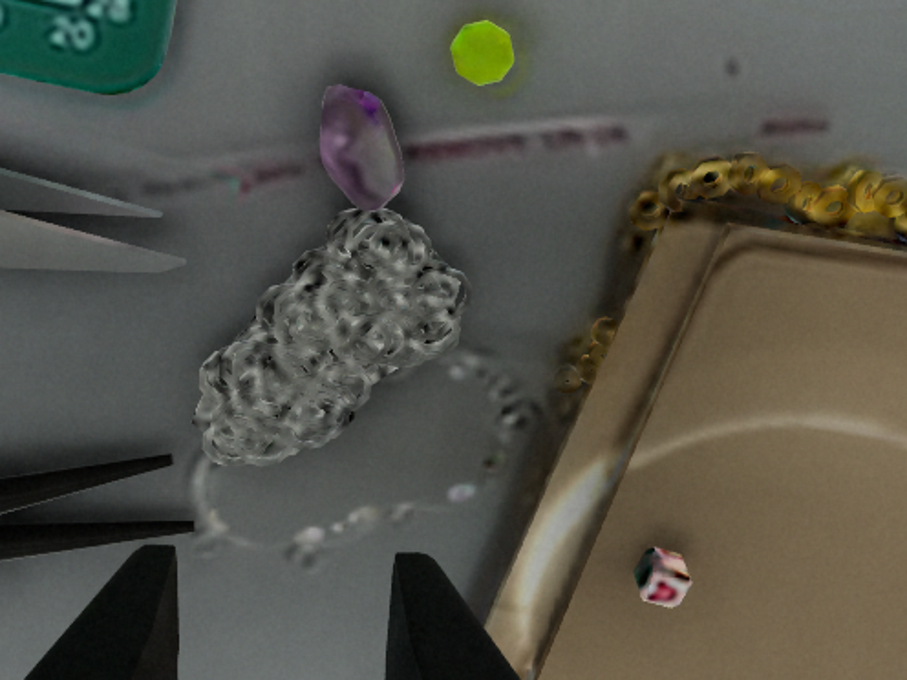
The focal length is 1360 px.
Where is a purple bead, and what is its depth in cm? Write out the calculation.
Position in the image: (346, 132)
Endpoints: (347, 88), (372, 211)
Size in pixels = √((372 − 347)² + (211 − 88)²) = 126 px
Real size ≈ 1.5 cm
Depth = focal length × real size / size in pixels = 1360 × 1.5 / 126 = 16.2 cm
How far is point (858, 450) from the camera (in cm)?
17.4
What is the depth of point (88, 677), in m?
0.086
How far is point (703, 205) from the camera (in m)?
0.161
